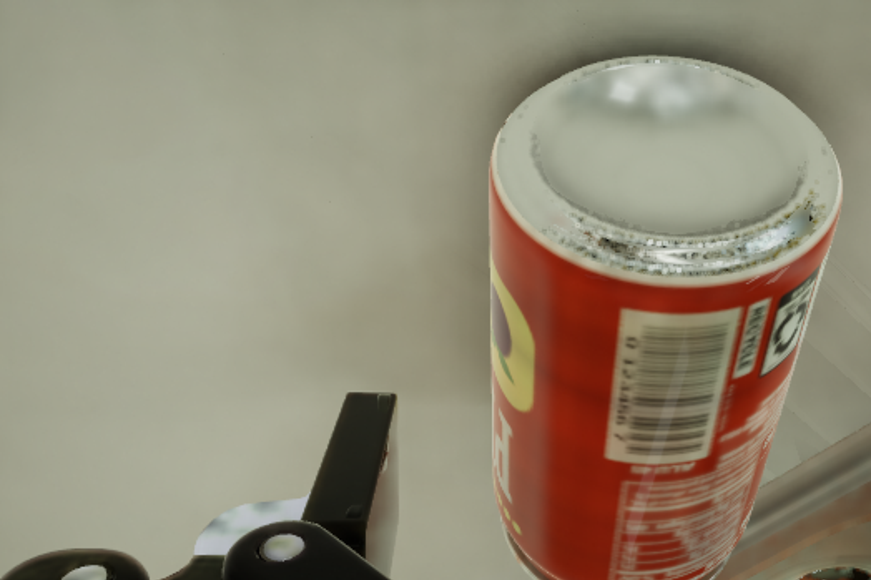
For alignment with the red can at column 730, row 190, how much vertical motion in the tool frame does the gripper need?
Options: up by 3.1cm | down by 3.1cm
up by 3.1cm

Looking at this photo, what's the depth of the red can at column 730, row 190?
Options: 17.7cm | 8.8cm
17.7cm

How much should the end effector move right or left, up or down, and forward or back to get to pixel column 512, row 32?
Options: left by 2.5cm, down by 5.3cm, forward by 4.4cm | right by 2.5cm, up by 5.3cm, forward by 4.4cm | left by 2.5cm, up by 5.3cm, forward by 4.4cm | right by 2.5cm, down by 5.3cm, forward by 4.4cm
left by 2.5cm, up by 5.3cm, forward by 4.4cm

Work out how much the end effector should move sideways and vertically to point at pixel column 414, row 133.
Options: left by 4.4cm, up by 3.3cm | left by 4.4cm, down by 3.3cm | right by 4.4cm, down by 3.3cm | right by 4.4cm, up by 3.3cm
left by 4.4cm, up by 3.3cm

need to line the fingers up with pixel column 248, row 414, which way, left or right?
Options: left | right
left

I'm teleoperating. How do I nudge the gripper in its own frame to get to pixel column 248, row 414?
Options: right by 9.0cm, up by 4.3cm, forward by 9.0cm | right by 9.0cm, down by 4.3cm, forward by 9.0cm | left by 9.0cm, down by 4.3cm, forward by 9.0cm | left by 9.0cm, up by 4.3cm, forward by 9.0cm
left by 9.0cm, down by 4.3cm, forward by 9.0cm

